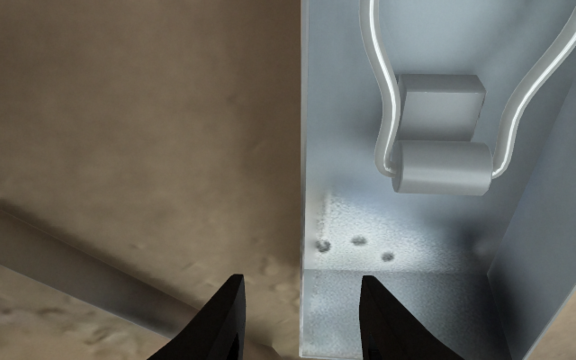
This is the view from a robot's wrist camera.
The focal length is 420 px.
Camera distance of pixel (389,9)?
Pixel (389,9) sits 14.0 cm from the camera.

quick q: pixel (369,157) under 29 cm from the cam?
yes

Does pixel (504,130) lie beyond 6 cm of the camera?
yes

Tell me whether pixel (405,148) is closer to the camera than pixel (424,341).
no

How far apart are pixel (504,130) and pixel (329,33) in real space, point to point?
In the real scene, pixel (504,130) and pixel (329,33) are separated by 6.6 cm, point to point.

ok so pixel (329,33) and pixel (344,350), which one is further away from the camera in this shot
Of pixel (329,33) and pixel (344,350), the one with the larger depth is pixel (344,350).

